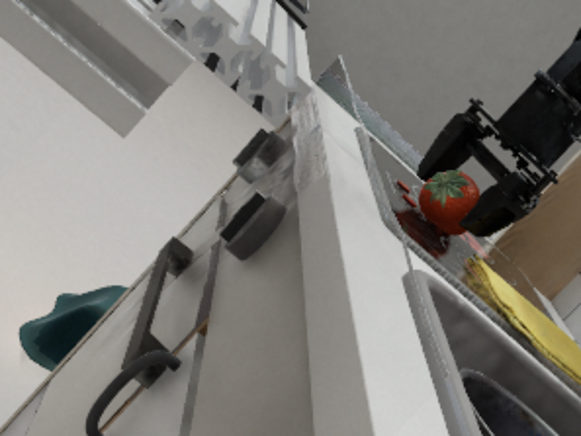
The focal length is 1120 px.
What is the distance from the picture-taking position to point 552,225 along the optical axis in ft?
3.033

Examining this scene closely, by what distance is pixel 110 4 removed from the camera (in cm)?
40.4

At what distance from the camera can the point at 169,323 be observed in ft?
2.360

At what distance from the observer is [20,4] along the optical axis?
40.4 cm

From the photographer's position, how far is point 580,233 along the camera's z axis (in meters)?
0.926

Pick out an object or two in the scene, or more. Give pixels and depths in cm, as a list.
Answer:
- yellow rag [568,356]: 68.6 cm

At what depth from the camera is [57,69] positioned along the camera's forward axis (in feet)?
1.345

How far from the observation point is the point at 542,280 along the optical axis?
938 millimetres

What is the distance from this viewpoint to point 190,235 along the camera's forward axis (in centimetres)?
90.2
